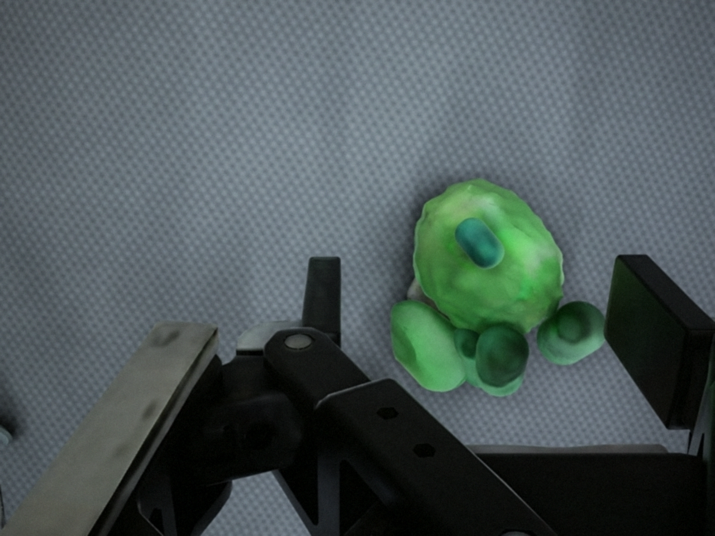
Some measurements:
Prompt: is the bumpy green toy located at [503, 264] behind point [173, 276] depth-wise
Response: No

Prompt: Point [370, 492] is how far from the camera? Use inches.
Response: Close to 4.1in.

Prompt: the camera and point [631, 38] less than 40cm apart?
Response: Yes

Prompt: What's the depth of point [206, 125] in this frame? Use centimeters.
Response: 19.8cm or so.

